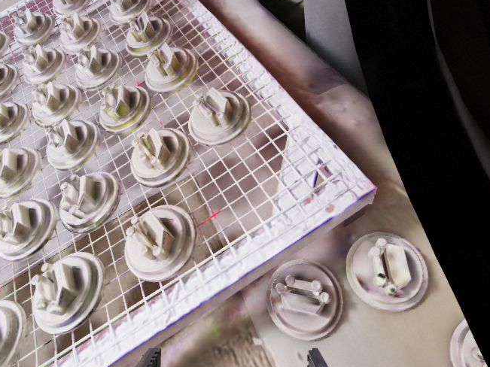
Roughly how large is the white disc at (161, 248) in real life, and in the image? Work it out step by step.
True span ≈ 6.4 cm
Edge pixels: (161, 205), (161, 281)
Span in pixels = 281 − 205 = 76 px
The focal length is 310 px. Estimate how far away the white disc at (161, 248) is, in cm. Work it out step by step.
Depth = focal length × true span ÷ span in pixels = 310 × 6.4 ÷ 76 = 26.1 cm
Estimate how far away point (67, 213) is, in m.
0.308
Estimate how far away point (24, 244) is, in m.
0.300
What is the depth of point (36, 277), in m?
0.257
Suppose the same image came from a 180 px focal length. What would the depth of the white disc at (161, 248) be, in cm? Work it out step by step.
Depth = focal length × true span ÷ span in pixels = 180 × 6.4 ÷ 76 = 15.2 cm
